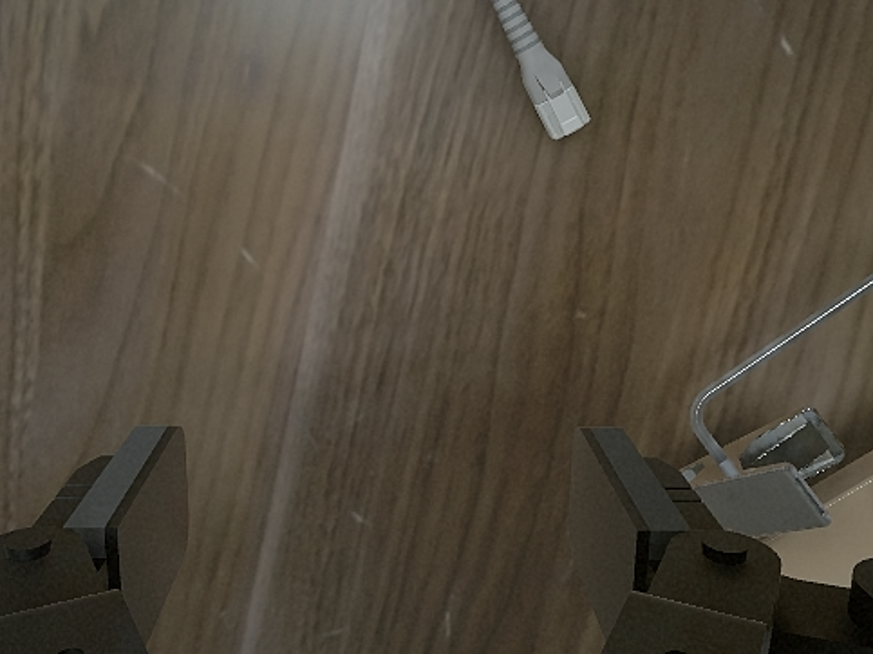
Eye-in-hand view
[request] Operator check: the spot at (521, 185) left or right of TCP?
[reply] right
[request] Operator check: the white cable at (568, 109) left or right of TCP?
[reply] right
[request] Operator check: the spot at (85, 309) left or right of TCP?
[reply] left
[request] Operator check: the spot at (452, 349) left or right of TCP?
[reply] right
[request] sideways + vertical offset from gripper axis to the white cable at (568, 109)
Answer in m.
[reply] right: 0.051 metres, up: 0.053 metres
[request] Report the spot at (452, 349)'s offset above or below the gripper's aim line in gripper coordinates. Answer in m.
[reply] down: 0.018 metres
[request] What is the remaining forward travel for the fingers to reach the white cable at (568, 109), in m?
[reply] 0.125 metres
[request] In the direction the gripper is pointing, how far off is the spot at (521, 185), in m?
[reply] 0.135 metres
